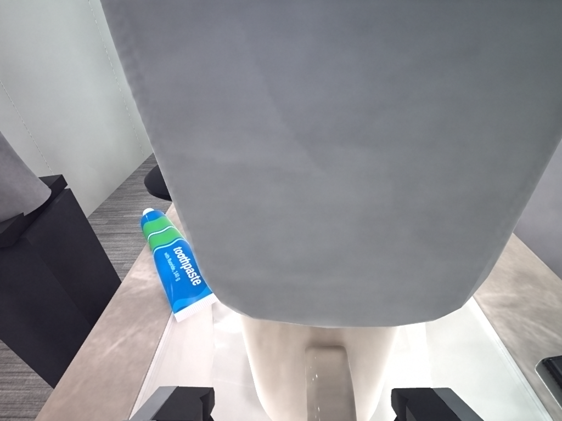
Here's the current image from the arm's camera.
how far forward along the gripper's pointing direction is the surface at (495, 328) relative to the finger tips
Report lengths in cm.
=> ~19.8cm
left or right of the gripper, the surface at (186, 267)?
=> left
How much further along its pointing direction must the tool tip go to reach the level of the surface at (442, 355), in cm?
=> ~26.6cm
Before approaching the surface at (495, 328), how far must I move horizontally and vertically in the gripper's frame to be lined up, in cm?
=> right 18.6cm and down 3.8cm
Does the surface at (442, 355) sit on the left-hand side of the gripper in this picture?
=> no
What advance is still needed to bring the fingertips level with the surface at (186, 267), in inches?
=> ~9.6in
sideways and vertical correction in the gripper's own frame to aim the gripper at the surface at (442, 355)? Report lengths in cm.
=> right 17.0cm and down 9.0cm
